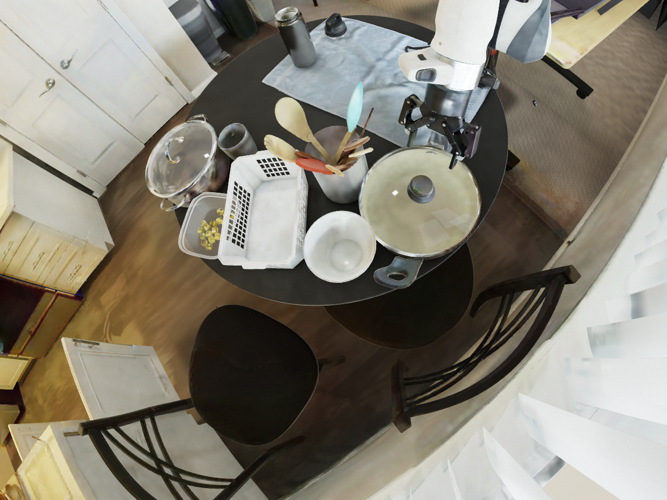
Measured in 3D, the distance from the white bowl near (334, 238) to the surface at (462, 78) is 18 in.
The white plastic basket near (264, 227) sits 34 in from the camera.
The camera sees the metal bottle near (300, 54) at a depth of 37 in.
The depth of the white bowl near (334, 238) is 31 in.
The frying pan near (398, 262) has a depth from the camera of 27 in.
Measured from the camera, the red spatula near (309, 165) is 25 in away.
